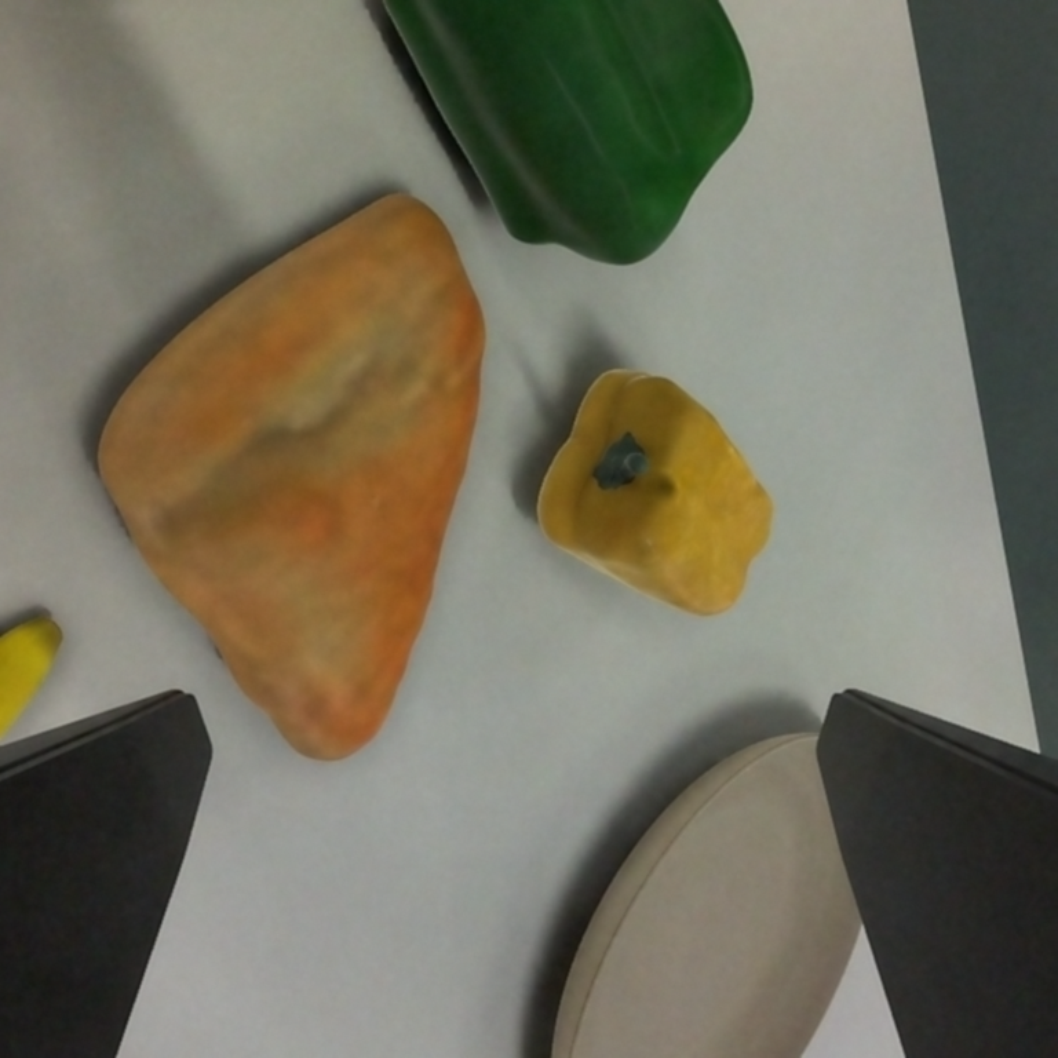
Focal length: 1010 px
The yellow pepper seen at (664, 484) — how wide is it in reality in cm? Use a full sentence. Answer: The real width of the yellow pepper seen at (664, 484) is roughly 5.8cm.
